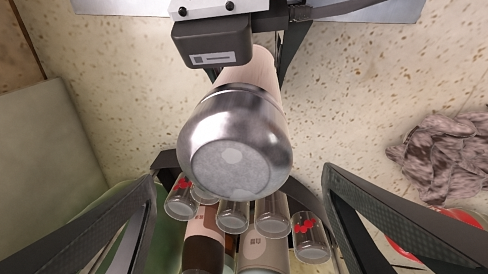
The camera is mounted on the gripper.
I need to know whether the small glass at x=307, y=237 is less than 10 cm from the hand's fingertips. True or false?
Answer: False.
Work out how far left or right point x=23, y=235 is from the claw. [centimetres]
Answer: Left: 29.8 cm.
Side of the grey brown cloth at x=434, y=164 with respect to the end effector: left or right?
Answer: Right.
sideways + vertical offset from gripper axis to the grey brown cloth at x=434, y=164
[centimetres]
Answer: Right: 28.4 cm and down: 11.0 cm.
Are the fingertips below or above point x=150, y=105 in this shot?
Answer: Below.
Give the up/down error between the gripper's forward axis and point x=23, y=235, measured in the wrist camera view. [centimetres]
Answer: Down: 20.7 cm.
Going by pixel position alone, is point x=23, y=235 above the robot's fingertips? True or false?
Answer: False.
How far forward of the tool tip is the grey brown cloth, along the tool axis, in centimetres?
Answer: 13.4 cm.
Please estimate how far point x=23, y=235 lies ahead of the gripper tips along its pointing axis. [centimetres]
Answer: 10.5 cm.
